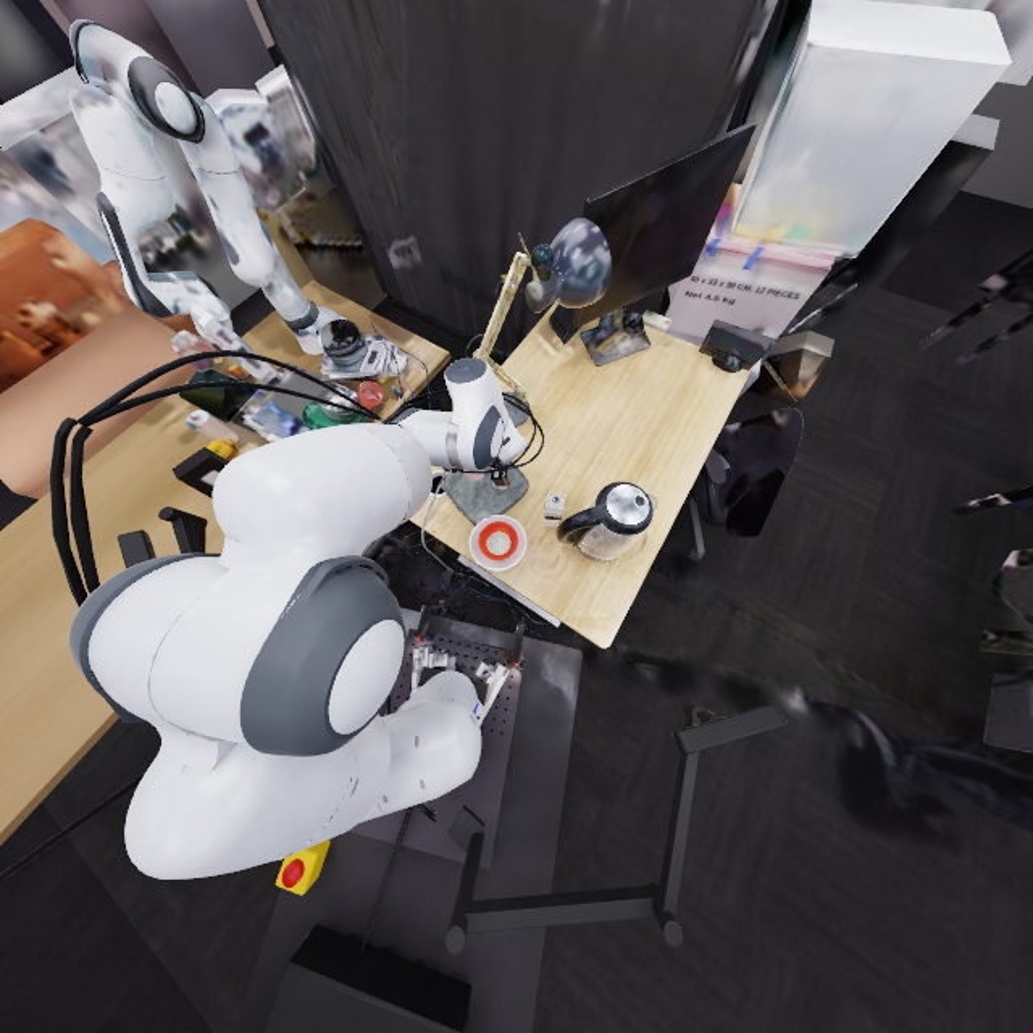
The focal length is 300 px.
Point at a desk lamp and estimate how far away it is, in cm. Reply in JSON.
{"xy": [573, 263], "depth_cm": 59.7}
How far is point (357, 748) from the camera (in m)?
0.276
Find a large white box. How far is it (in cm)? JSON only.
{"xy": [886, 60], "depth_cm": 65.8}
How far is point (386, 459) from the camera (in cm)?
26.4
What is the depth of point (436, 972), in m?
0.625
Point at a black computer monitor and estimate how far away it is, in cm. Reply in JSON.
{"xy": [688, 186], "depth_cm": 74.3}
